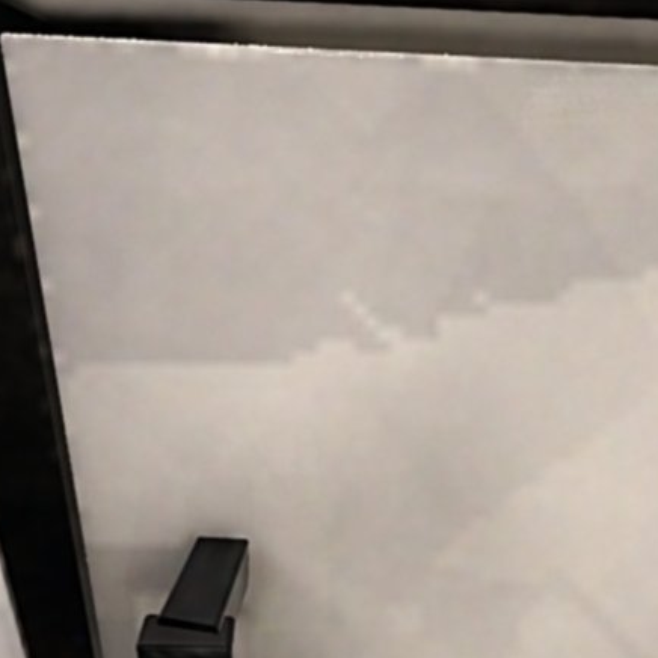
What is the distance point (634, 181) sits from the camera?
0.09m

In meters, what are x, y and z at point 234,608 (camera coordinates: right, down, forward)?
(-0.019, 0.056, 0.096)

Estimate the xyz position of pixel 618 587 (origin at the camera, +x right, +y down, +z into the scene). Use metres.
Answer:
(0.063, 0.059, 0.115)

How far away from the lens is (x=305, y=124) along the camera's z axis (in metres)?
0.09

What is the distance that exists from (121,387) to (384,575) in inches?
2.66

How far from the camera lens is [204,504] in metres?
0.10

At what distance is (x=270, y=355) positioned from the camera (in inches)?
3.74

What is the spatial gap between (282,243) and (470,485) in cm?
5.8

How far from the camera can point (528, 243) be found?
9.3 centimetres

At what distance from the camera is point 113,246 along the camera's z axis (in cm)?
8.9

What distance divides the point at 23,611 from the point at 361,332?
98 millimetres

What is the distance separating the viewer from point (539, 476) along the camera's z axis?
0.10 m

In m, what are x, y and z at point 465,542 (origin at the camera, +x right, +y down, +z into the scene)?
(0.028, 0.047, 0.109)

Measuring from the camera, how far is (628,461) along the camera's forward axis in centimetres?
10.5

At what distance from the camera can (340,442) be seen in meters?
0.10
